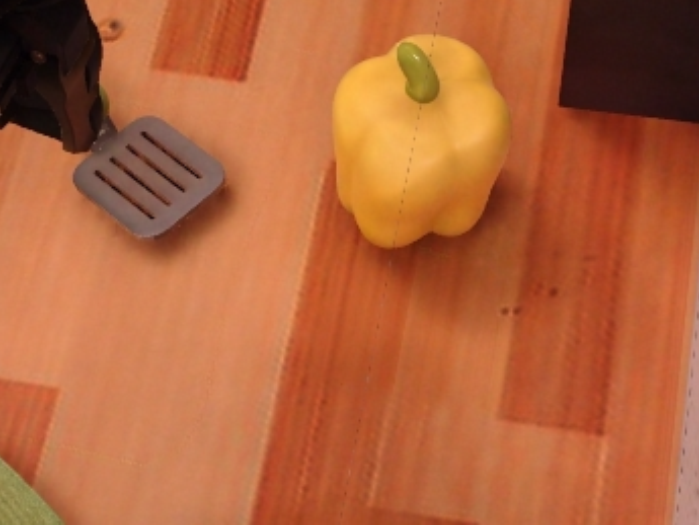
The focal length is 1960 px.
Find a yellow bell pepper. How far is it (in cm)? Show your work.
Position in the image: (371, 157)
Edges: (334, 155), (512, 120)
Apparent size = √((512 − 334)² + (155 − 120)²) = 181 px
Physical size ≈ 5.0 cm
Distance from the camera = focal length × physical size ÷ apparent size = 1960 × 5.0 ÷ 181 = 54.1 cm
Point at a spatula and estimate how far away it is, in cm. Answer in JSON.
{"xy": [134, 140], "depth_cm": 57.5}
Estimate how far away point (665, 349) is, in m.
0.542
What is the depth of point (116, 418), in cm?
53.2
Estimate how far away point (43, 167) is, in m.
0.574
